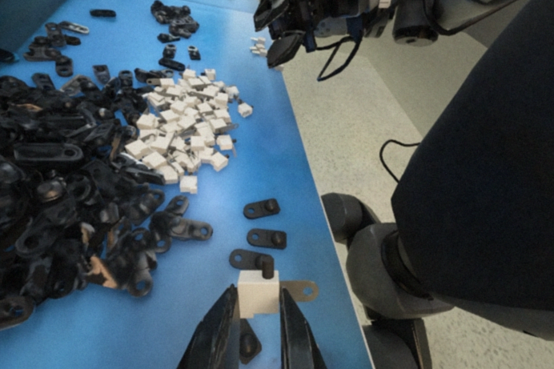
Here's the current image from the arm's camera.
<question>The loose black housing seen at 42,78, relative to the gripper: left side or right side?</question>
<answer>left</answer>
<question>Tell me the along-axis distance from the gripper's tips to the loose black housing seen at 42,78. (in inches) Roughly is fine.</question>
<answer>11</answer>
